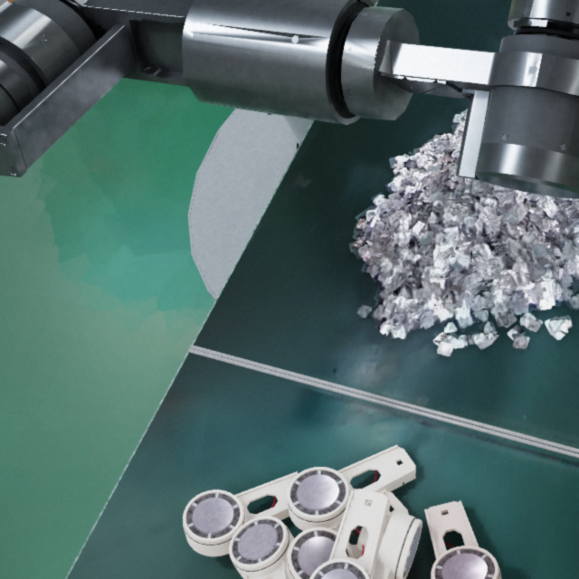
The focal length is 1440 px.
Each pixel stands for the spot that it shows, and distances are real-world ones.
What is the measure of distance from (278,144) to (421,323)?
0.73 metres

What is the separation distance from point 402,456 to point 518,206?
0.21m

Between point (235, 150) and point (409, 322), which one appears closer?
point (409, 322)

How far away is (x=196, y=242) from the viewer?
171.7cm

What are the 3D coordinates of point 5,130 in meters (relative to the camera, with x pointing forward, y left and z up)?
(0.771, 0.152, 0.085)

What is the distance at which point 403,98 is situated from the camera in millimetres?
803

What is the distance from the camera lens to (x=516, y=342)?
1.03 meters

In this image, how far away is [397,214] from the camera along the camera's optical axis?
1.12 meters

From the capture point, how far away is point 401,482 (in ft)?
3.25

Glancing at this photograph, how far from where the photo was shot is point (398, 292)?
1.08 meters

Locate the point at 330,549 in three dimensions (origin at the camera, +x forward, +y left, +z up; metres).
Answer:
(0.946, -0.027, -0.171)

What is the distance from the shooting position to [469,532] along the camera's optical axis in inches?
37.05

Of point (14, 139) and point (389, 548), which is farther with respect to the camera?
point (389, 548)

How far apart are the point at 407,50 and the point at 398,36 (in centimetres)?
2.2

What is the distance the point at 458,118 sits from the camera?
1.17 m

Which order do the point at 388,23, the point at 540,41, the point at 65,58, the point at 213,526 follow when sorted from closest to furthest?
the point at 540,41, the point at 388,23, the point at 65,58, the point at 213,526

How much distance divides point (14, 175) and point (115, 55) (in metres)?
0.10

